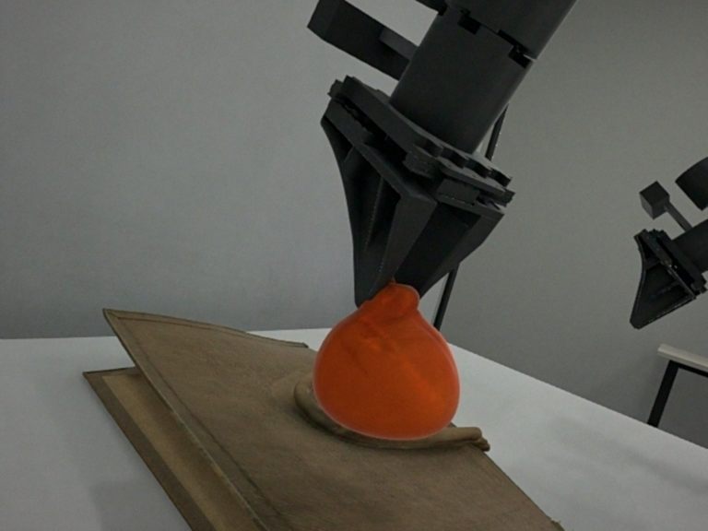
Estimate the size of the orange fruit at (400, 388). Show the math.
Actual span ≈ 7.6 cm
Edge pixels: (343, 319), (437, 432)
Apparent span = sqrt((437 - 343)^2 + (432 - 319)^2) = 147 px
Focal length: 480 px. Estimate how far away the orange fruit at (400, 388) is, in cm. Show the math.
Distance from the camera = focal length * actual span / apparent span = 480 * 7.6 / 147 = 24.8 cm
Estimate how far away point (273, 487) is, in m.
0.29
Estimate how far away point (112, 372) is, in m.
0.48
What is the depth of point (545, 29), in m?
0.23
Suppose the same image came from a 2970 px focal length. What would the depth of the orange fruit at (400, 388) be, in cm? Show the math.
Distance from the camera = focal length * actual span / apparent span = 2970 * 7.6 / 147 = 153.6 cm
